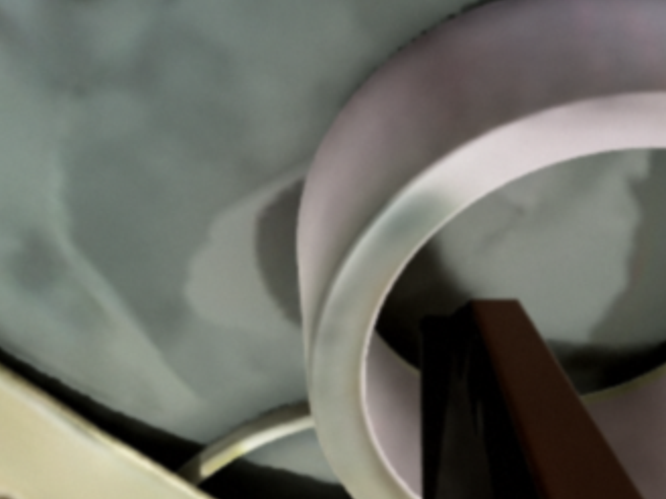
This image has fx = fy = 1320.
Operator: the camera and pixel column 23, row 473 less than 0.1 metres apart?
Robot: Nope.
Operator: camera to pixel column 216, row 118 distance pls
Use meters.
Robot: About 0.242 metres.
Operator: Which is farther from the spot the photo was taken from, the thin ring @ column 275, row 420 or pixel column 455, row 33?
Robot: The thin ring @ column 275, row 420.
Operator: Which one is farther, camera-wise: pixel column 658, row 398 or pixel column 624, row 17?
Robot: Pixel column 658, row 398.
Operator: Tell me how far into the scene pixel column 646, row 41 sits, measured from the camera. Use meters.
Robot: About 0.210 metres.
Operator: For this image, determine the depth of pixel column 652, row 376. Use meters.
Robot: About 0.274 metres.
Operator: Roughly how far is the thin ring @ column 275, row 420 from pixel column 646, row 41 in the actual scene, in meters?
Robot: About 0.115 metres.
